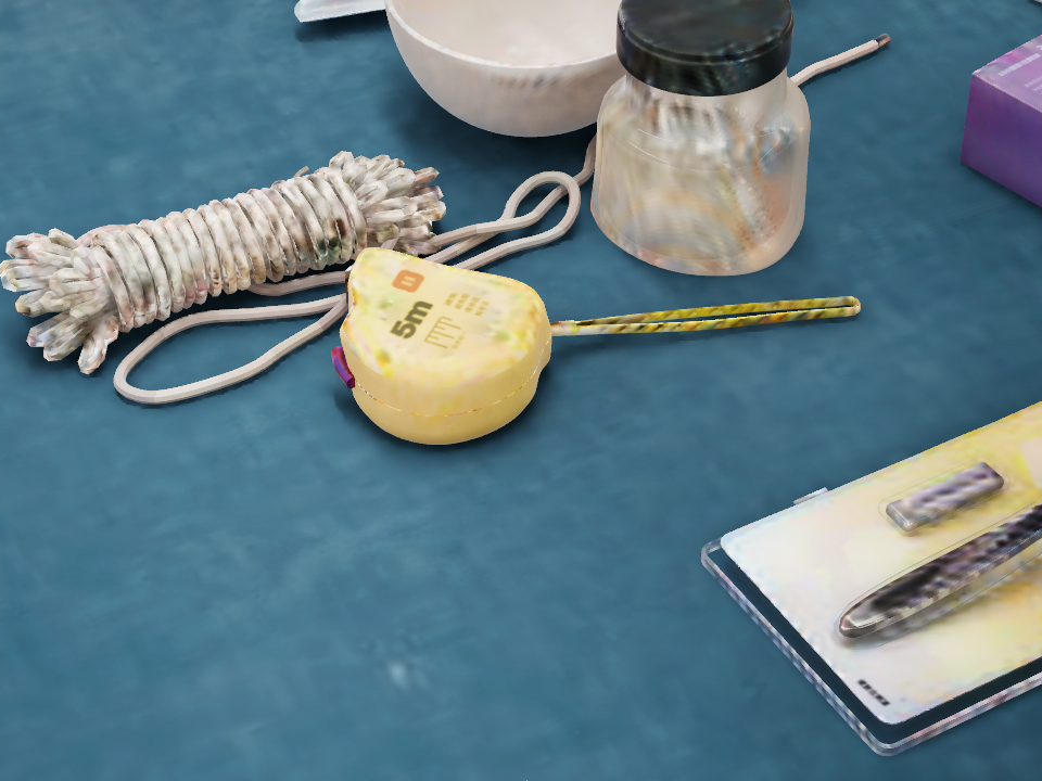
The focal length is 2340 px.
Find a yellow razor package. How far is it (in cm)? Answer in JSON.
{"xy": [994, 599], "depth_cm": 75.3}
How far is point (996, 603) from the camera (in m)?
0.752
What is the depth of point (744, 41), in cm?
84.5
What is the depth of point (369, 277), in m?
0.846
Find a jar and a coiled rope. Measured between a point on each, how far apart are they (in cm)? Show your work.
Jar: at (696, 158), depth ≈ 86.2 cm
Coiled rope: at (238, 233), depth ≈ 87.1 cm
Offset across the image ≈ 17.2 cm
Depth offset = 87.1 − 86.2 = 0.9 cm
Distance = √(offset across the image² + depth offset²) = √(17.2² + 0.9²) = 17.2 cm
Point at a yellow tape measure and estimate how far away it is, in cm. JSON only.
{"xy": [457, 335], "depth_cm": 82.0}
